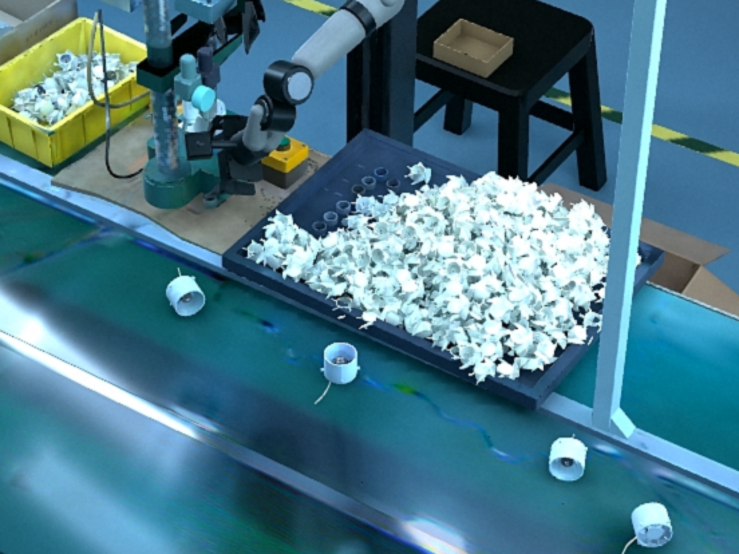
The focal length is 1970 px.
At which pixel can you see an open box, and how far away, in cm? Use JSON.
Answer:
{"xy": [479, 50], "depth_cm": 412.7}

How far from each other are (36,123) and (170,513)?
0.850 meters

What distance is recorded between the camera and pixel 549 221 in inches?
124.30

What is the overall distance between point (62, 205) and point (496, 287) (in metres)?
0.782

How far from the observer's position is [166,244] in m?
3.223

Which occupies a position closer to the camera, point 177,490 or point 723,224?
point 177,490

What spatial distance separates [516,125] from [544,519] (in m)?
1.422

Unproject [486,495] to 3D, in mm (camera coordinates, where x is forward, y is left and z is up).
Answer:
(2837, -169, -316)

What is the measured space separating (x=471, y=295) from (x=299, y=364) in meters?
0.287

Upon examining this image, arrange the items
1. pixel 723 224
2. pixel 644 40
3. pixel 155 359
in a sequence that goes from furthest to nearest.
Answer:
pixel 723 224 > pixel 155 359 > pixel 644 40

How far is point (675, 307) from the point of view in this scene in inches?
123.21

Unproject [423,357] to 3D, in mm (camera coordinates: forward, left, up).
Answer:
(3011, -83, -124)

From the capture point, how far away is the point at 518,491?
9.329ft

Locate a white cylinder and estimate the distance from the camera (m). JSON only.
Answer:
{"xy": [648, 522], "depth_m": 2.738}

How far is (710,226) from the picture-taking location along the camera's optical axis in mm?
4410

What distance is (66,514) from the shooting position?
2780mm

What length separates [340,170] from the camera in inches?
131.91

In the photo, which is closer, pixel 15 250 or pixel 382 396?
pixel 382 396

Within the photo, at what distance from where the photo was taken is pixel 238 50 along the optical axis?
16.092 feet
